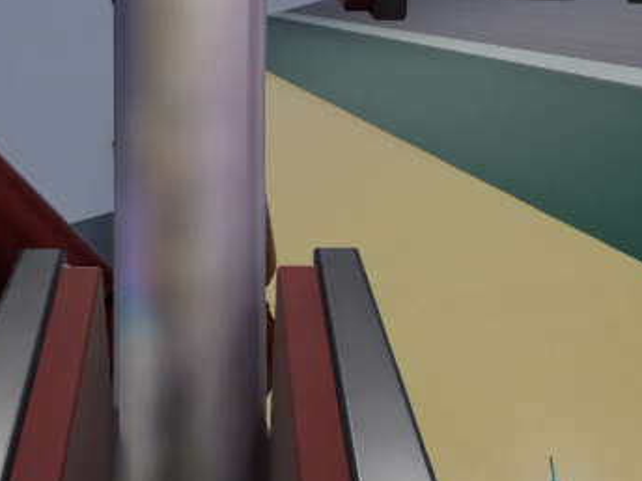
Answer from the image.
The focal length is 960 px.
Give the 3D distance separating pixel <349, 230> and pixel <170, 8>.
The distance from pixel <349, 230> to pixel <170, 8> is 1107 mm.
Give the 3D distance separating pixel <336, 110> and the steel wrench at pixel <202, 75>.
The distance from pixel <336, 110> to the steel wrench at pixel <202, 75> is 1868 mm.
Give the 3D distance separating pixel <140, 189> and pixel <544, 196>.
The distance from pixel <140, 189> to pixel <544, 196> is 1118 mm.
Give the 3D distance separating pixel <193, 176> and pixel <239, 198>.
The distance from pixel <193, 176> to pixel <239, 198> is 5 mm.
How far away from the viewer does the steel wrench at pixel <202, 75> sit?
Along the camera's viewing axis, the steel wrench at pixel <202, 75> is 84 mm out.
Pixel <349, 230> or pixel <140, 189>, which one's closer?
Of pixel <140, 189> and pixel <349, 230>, nearest the camera position is pixel <140, 189>.
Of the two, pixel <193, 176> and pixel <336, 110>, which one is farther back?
Between pixel <193, 176> and pixel <336, 110>, the more distant from the lens is pixel <336, 110>.
